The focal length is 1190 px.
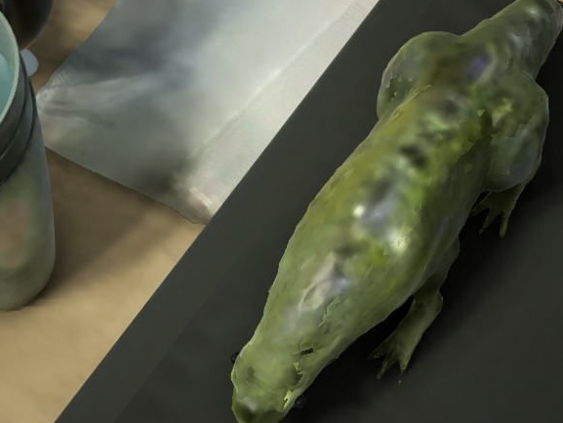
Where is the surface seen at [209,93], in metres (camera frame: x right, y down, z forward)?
(-0.037, -0.061, 0.609)

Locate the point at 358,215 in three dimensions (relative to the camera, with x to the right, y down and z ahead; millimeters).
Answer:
(18, 1, 285)

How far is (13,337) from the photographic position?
55.7 centimetres

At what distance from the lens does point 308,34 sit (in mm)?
623

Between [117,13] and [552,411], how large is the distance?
38.6 cm

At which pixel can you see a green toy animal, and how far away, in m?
(466, 90), 0.301 m

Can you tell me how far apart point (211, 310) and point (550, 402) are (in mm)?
97

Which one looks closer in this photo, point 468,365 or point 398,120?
point 398,120

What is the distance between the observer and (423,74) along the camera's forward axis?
0.307 meters

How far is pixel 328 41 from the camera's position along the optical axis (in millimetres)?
620

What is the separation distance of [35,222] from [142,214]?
0.092 meters

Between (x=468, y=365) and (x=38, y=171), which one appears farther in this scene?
(x=38, y=171)

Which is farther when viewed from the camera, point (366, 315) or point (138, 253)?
point (138, 253)

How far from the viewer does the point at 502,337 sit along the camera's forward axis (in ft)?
1.082

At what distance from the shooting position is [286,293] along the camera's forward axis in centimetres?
28.3

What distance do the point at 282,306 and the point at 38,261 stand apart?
0.269 metres

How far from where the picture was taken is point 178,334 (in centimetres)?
33.4

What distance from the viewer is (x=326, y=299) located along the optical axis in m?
0.280
